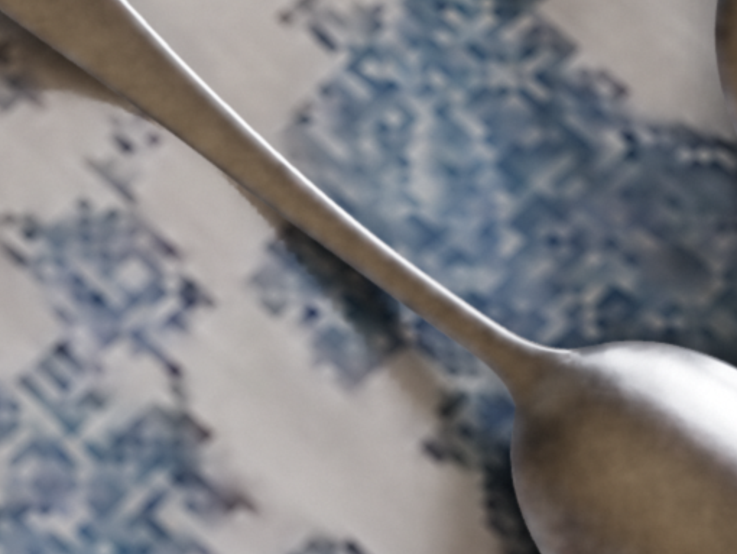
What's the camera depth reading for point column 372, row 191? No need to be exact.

Looks like 40 centimetres.

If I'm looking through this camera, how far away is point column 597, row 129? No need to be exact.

Point column 597, row 129 sits about 41 centimetres away.

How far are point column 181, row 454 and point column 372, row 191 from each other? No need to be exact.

roughly 4 centimetres

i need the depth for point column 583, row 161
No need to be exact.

The depth is 41 centimetres.

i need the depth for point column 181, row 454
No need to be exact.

Its depth is about 39 centimetres.

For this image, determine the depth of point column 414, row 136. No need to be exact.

I'd estimate 41 centimetres.

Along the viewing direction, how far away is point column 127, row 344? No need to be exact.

I'd estimate 39 centimetres.

